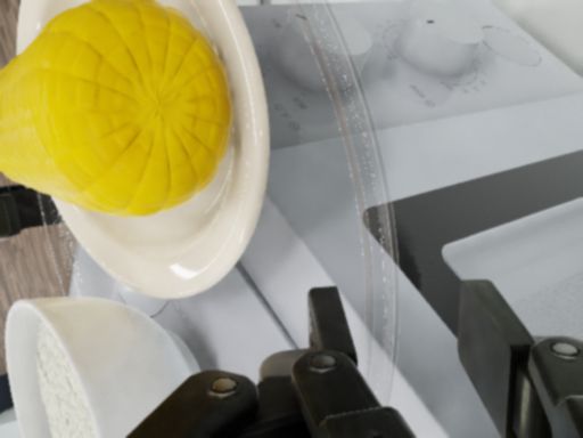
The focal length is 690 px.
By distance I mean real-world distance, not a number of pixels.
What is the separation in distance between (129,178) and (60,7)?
0.468 feet

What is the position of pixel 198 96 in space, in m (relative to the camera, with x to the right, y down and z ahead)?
(-0.023, -0.030, 0.169)

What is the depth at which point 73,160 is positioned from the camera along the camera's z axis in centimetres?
16.2

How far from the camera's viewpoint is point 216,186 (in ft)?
0.715

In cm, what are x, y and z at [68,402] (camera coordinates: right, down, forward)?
(-7.9, 6.5, 24.4)

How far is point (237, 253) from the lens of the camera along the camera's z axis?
0.637ft

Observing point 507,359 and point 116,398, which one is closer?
point 507,359

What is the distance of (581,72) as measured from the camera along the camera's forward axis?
398 mm

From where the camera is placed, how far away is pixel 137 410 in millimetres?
217

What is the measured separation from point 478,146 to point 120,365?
0.167 meters

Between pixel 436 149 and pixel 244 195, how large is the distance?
11.7 centimetres

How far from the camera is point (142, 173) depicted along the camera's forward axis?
164 millimetres

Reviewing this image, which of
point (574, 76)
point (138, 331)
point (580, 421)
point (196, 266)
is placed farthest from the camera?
point (574, 76)

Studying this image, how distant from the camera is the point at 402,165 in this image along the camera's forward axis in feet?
0.848

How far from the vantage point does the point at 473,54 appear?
0.325m

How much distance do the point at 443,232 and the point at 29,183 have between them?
142 millimetres

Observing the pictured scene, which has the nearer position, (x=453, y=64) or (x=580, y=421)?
(x=580, y=421)
